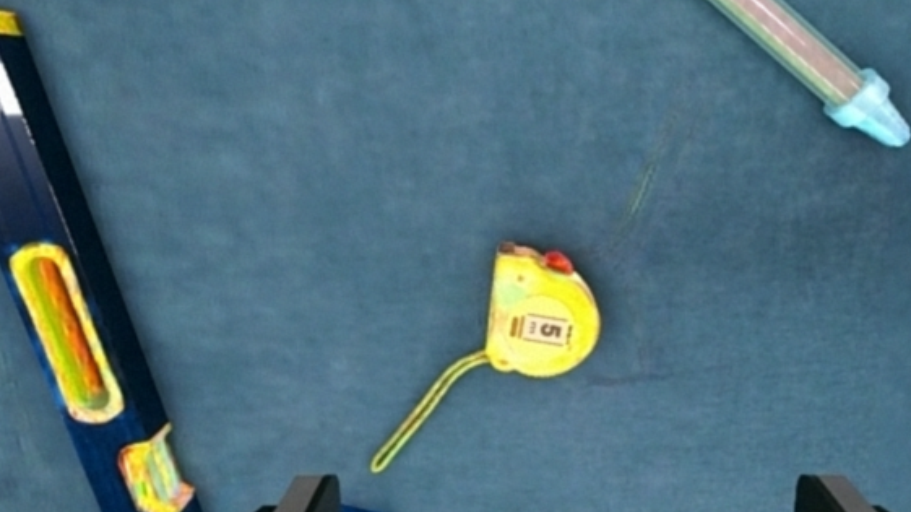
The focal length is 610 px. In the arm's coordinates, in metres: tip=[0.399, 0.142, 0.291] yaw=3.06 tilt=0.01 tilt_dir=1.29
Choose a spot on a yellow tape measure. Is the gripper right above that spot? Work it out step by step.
Yellow tape measure: at (523, 322)
Spot straight below the gripper: (534, 220)
Offset right in the picture ≈ -0.007 m
Offset up in the picture ≈ -0.054 m
Picture right, in the arm's axes = (cos(yaw), sin(yaw)) = (cos(3.06), sin(3.06)) = (-0.997, 0.082)
Picture up, in the arm's axes = (-sin(yaw), cos(yaw)) = (-0.082, -0.997)
Move = offset right × picture right + offset up × picture up = -0.007 × (-0.997, 0.082) + (-0.054) × (-0.082, -0.997) = (0.011, 0.053) m
Goal = tip + move = (0.399, 0.142) + (0.011, 0.053) = (0.410, 0.195) m
Length of the move = √(0.011² + 0.053²) = 0.054 m
Lined up (within 0.02 m)? 0.054 ≥ 0.02, so no
